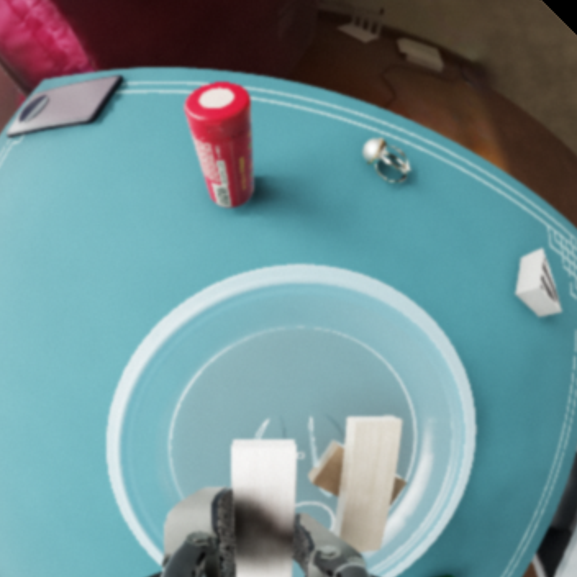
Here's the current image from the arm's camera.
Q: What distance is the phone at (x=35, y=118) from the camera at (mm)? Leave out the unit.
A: 210
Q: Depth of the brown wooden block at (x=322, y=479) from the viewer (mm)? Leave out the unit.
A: 147
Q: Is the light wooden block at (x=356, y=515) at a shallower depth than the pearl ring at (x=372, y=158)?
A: yes
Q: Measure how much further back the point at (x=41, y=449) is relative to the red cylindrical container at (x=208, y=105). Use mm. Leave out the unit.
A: 24
